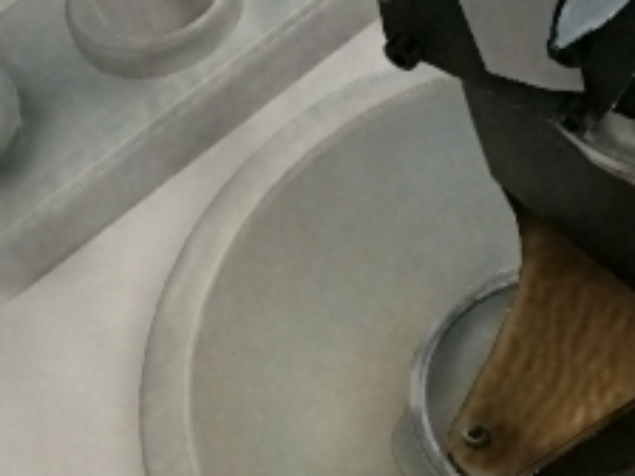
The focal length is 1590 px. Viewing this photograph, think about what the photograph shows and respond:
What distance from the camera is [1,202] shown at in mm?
340

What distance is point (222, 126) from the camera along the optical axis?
0.353 metres

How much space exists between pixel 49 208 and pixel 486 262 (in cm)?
10.2

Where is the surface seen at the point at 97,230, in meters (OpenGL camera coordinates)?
(-0.047, 0.002, -0.347)

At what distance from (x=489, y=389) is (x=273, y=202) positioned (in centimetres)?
12.2

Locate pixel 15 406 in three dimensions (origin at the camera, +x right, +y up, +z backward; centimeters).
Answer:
(-6.0, -3.4, -32.7)

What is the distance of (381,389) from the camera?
14.33 inches

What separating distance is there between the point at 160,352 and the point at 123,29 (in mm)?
103

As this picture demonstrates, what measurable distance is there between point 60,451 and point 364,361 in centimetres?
7.7

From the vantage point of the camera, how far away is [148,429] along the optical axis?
315 millimetres

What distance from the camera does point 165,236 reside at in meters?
0.343

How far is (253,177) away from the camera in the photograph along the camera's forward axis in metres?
0.344

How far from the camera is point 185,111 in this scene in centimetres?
34.5

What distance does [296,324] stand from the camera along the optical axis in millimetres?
353

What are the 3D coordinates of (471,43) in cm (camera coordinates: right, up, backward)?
(1.8, 2.3, -18.5)

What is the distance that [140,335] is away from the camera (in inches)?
13.02
